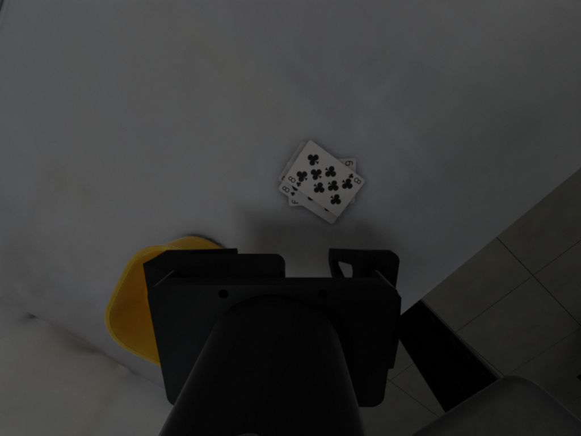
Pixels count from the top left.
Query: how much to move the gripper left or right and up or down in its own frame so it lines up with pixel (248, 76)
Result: Left by 4.0 cm / up by 18.4 cm
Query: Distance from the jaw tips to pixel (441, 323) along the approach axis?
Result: Around 16.9 cm
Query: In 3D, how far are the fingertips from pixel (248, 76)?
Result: Around 20.0 cm
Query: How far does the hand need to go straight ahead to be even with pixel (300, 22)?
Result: Around 6.6 cm
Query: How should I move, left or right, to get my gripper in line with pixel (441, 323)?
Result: Right
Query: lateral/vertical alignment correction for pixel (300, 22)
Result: Right by 1.7 cm / up by 23.2 cm
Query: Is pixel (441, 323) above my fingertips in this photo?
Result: No
